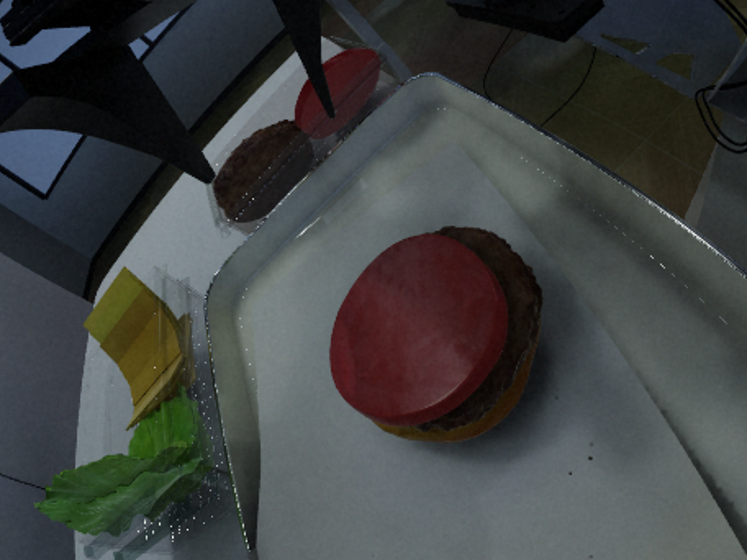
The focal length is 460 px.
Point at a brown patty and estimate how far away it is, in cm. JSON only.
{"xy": [241, 171], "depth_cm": 31.9}
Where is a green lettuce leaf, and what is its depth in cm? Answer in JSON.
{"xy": [87, 518], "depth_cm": 20.8}
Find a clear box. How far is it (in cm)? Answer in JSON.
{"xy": [194, 519], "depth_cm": 24.8}
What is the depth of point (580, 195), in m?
0.215
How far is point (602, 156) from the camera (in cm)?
119.1
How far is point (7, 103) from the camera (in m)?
0.092
